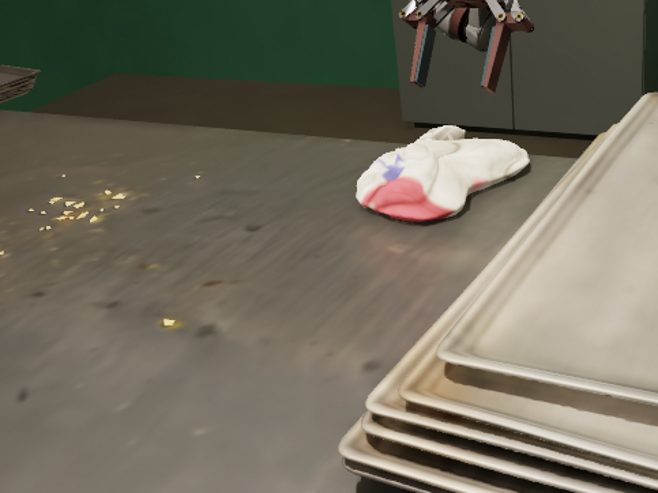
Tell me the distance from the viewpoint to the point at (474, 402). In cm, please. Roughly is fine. That's 47 centimeters.
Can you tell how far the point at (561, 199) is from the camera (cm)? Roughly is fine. The camera is 63 centimeters from the point at (561, 199).
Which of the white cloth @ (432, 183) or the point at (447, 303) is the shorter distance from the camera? The point at (447, 303), it seems.
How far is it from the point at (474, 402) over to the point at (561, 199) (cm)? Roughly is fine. I'd say 22 centimeters.
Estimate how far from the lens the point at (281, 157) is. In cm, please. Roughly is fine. It's about 97 centimeters away.
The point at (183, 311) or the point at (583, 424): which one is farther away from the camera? The point at (183, 311).
